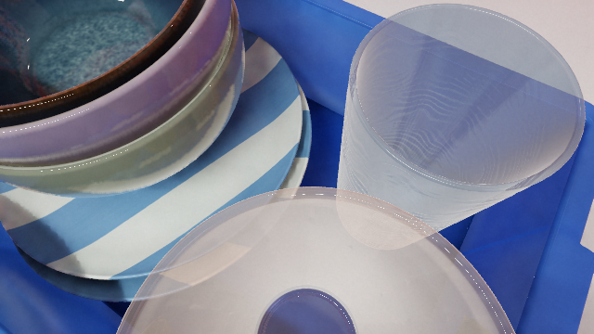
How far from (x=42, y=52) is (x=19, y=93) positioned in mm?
31

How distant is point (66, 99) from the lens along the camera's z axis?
115mm

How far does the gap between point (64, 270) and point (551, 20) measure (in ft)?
1.45

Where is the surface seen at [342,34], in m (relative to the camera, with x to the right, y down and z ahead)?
(0.028, -0.082, 0.209)

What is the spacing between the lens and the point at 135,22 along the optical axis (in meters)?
0.20

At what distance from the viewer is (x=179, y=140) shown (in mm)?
151

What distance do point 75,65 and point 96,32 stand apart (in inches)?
0.99

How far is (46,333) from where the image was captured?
0.488 feet

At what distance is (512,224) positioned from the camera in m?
0.18

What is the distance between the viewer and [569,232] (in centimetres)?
14.5

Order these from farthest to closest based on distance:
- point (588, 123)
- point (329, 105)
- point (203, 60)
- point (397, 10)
point (397, 10) → point (329, 105) → point (588, 123) → point (203, 60)

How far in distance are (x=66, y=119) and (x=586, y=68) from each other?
0.39 m

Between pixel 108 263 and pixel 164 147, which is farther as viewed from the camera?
pixel 108 263

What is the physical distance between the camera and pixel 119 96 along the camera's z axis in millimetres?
119

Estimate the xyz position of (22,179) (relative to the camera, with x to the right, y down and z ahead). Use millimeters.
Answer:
(-112, 5, 138)

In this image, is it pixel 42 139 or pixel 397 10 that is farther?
pixel 397 10

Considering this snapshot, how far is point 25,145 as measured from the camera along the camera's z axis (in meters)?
0.12
